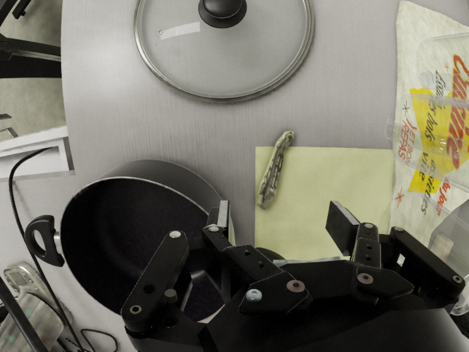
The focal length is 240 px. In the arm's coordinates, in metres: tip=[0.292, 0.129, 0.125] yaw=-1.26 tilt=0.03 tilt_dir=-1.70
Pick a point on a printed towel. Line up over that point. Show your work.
Printed towel: pixel (422, 23)
Going straight down, the gripper lands at: (253, 155)
Gap right in the image ~ 0.285 m
Gap up in the image ~ 0.246 m
Image right, in the arm's axes = (cos(yaw), sin(yaw)) = (cos(-1.26), sin(-1.26)) = (0.306, -0.952)
Image up, in the arm's axes = (-sin(yaw), cos(yaw)) = (0.952, 0.306)
Move = gap right * image right + gap up * image up = 0.285 * (0.306, -0.952) + 0.246 * (0.952, 0.306) = (0.321, -0.196) m
Goal = tip + move = (0.292, 0.129) + (0.321, -0.196) = (0.613, -0.067) m
Length of the move = sqrt(0.321**2 + (-0.196)**2) = 0.376 m
Lined up before moving (within 0.02 m)? 0.376 >= 0.02, so no
